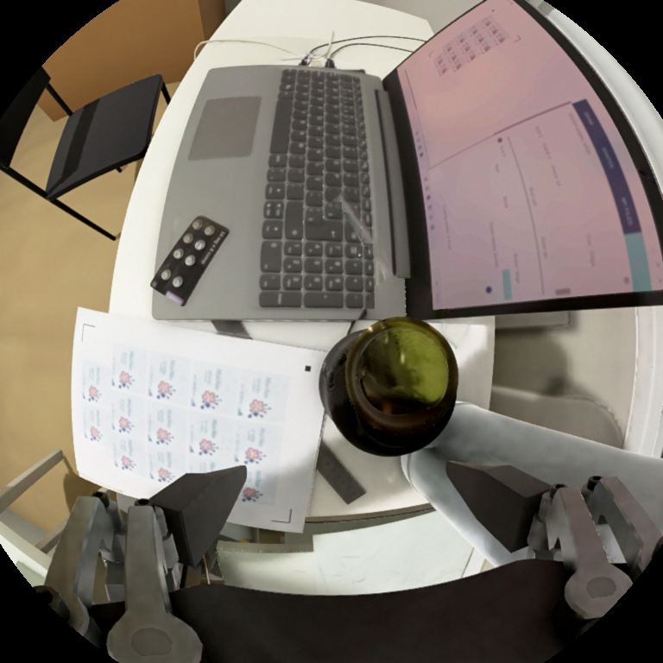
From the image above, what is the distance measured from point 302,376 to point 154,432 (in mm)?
170

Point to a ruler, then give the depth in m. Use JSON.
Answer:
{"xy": [344, 486], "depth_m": 0.260}

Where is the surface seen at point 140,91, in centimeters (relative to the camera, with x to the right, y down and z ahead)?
(-62.0, -77.6, 46.9)

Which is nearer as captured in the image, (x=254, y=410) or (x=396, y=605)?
(x=396, y=605)

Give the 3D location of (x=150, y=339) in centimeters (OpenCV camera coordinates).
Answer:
(-18.0, 0.8, 22.9)

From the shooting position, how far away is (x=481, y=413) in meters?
0.215

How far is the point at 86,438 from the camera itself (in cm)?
20.9

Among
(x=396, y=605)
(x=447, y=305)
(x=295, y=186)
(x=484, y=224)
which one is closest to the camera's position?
(x=396, y=605)

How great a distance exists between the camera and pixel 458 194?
19.9 cm

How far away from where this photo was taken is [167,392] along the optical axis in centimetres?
23.1

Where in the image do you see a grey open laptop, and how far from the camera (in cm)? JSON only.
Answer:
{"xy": [496, 152], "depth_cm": 15.7}

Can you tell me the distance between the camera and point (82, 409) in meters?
0.210

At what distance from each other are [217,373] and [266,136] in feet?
0.836

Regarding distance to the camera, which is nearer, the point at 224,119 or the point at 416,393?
the point at 416,393

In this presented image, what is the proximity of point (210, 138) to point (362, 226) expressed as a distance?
200mm

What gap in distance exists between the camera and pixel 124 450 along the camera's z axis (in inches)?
8.62

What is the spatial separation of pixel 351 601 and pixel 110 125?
1.050 metres

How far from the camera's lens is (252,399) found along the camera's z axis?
244mm

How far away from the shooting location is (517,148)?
0.140m
